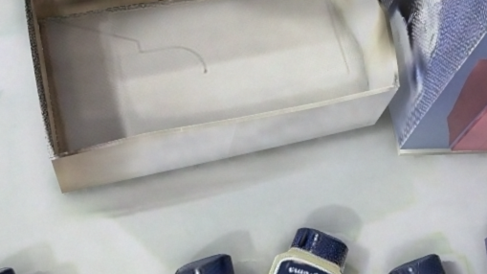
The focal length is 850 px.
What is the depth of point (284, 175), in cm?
49.4
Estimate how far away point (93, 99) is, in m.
0.487
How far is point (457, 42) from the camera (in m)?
0.414
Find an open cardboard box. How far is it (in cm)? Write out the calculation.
Location: (180, 106)
Opposite edges: (35, 80), (389, 20)
Apparent size = √((389 − 35)² + (80 − 20)²) = 359 px
Physical size ≈ 20.6 cm
Depth = focal length × physical size / apparent size = 850 × 20.6 / 359 = 48.8 cm
